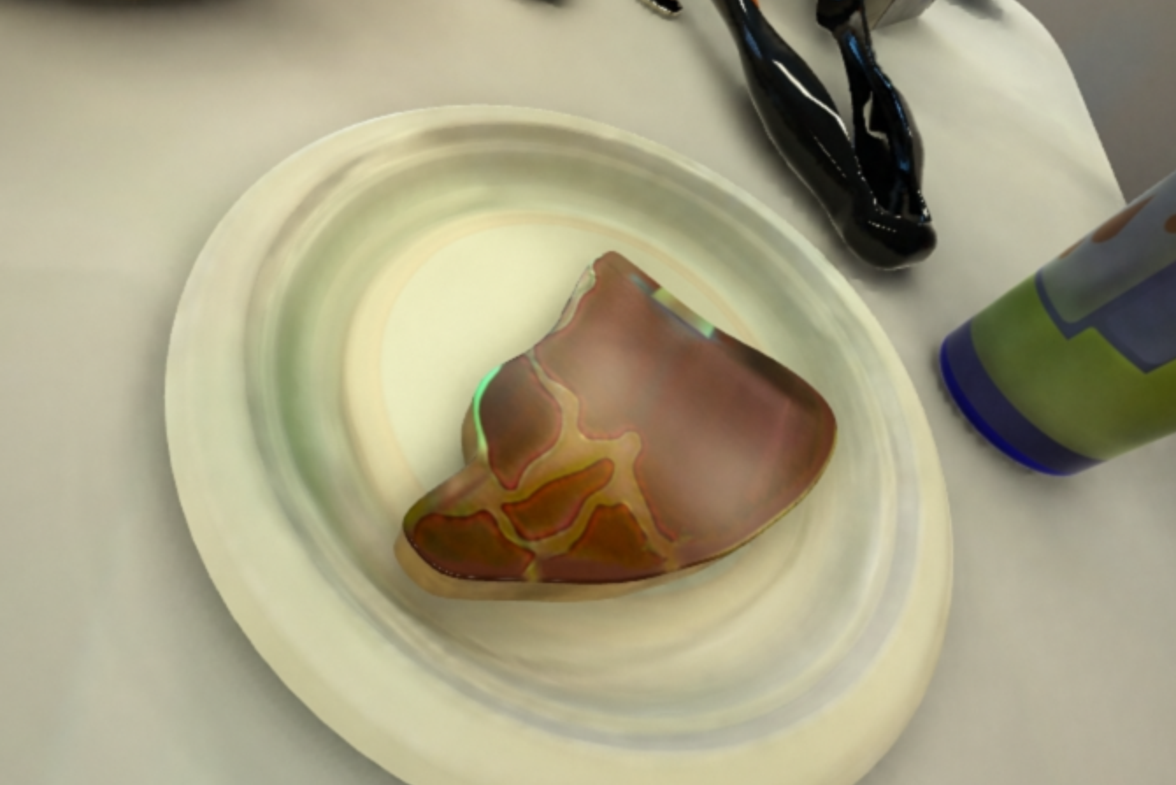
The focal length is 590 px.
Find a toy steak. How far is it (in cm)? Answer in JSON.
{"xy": [611, 499], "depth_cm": 9.6}
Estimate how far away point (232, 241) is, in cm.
9.9
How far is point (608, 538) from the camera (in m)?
0.092
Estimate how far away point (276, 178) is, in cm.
11.1
